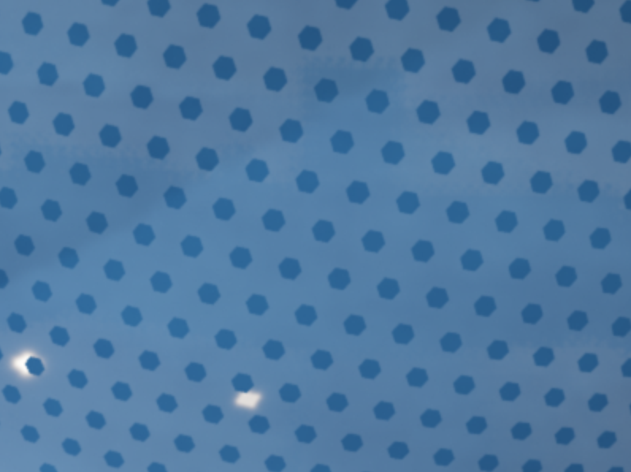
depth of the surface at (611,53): 60 mm
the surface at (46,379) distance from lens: 67 mm
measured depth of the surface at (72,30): 61 mm
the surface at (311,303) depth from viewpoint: 62 mm
